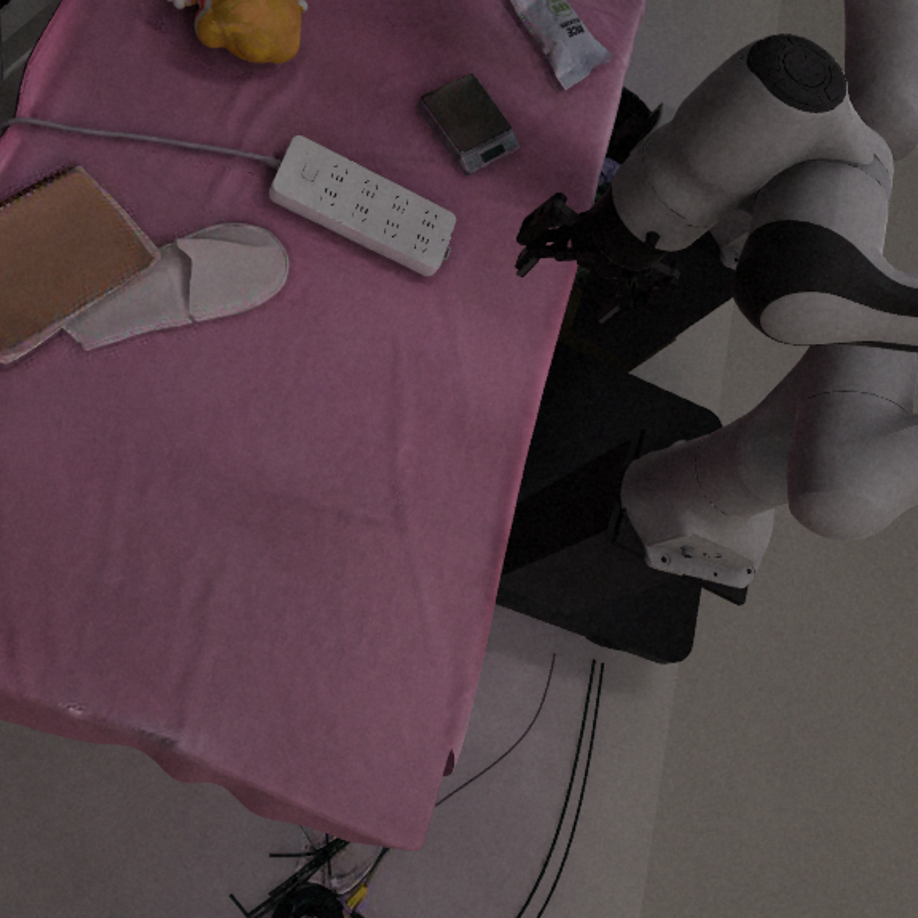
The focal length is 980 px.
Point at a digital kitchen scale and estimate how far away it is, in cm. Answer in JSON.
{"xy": [469, 110], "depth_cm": 134.8}
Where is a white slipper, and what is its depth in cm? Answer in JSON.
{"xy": [182, 292], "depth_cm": 112.9}
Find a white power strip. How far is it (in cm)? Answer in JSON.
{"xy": [311, 192], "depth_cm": 120.5}
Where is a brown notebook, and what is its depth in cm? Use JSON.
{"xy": [27, 294], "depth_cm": 105.5}
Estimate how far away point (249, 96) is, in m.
1.245
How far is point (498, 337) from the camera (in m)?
1.281
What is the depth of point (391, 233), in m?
1.230
